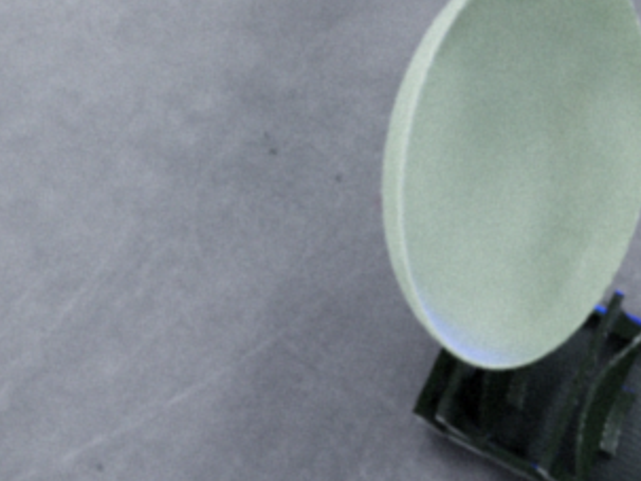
depth gap the surface at (229, 39) vs the green plate located at (517, 77)	0.24 m
distance camera to the surface at (246, 1)	0.69 m
the surface at (240, 371) depth from viewpoint	0.61 m
extra depth of the surface at (386, 316) over the surface at (447, 58)	0.20 m
depth reading for the surface at (20, 401)	0.63 m
camera depth of the surface at (517, 140)	0.45 m
